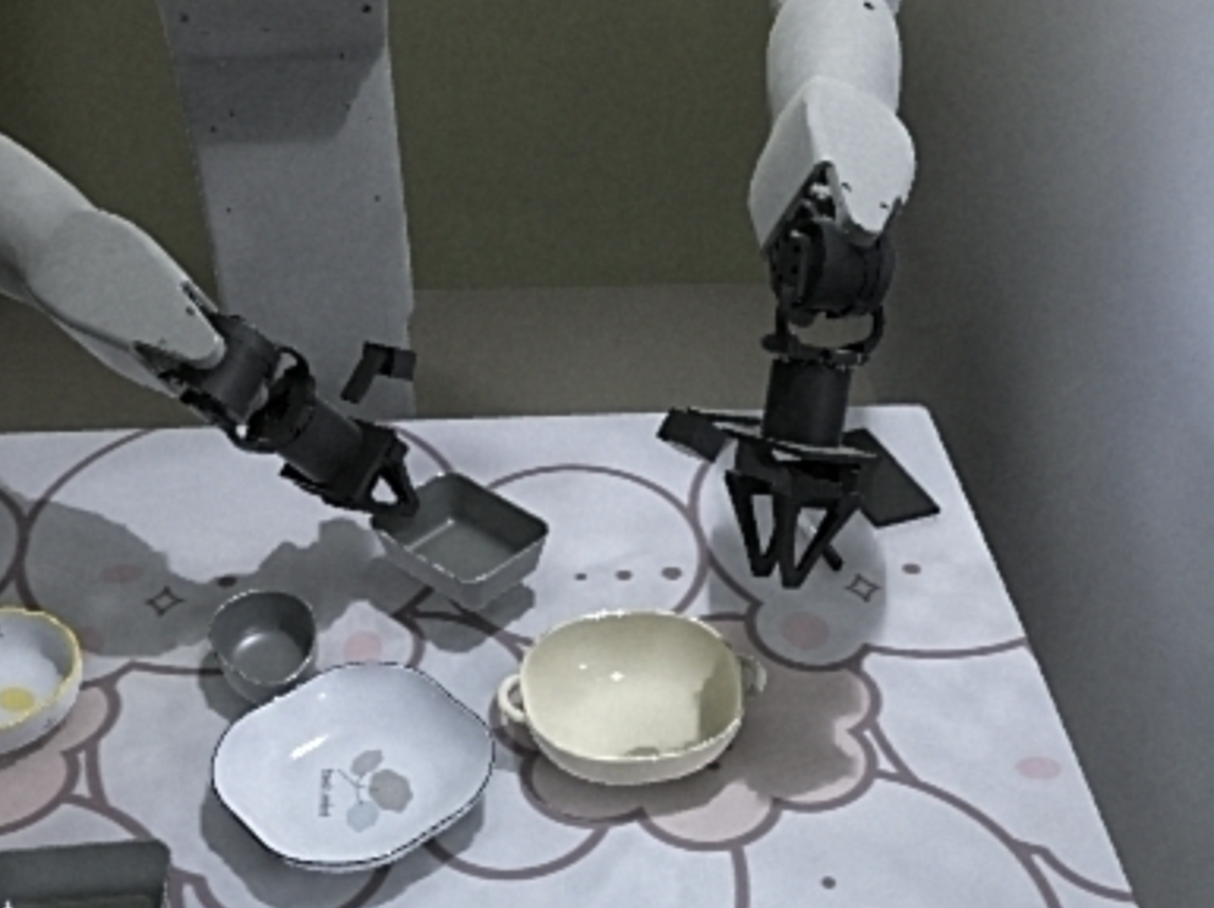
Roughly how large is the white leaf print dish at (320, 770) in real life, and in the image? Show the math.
Physical span ≈ 18.5 cm
Edge pixels: (242, 828), (465, 706)
Span in the image = sqrt((465 - 242)^2 + (828 - 706)^2) = 254 px
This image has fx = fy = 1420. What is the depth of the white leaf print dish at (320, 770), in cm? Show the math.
Distance from the camera = focal length * physical span / span in the image = 1420 * 18.5 / 254 = 103.4 cm
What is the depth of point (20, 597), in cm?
121.2
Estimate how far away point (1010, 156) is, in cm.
202.6
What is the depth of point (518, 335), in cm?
299.9
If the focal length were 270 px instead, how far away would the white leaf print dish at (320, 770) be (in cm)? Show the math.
Distance from the camera = focal length * physical span / span in the image = 270 * 18.5 / 254 = 19.7 cm
